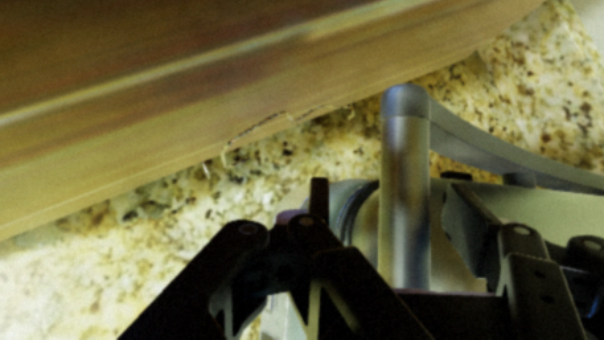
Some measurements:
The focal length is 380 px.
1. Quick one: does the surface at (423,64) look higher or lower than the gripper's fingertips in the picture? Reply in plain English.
In the picture, the surface at (423,64) appears higher than the gripper's fingertips.
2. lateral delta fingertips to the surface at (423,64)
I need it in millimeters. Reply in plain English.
With respect to the gripper tips, the lateral displacement of the surface at (423,64) is 62mm to the right.
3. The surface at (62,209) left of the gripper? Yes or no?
yes
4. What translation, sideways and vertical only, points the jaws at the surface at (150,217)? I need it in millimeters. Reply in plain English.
Before approaching the surface at (150,217), the arm must first move 166mm to the left and 77mm down.
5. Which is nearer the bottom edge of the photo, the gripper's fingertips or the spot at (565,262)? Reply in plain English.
The spot at (565,262) is nearer the bottom of the photo than the gripper's fingertips.
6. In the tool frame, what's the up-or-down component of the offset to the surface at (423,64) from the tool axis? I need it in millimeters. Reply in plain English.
From the hand camera's perspective, the surface at (423,64) is offset from the gripper centerline by 40mm up.
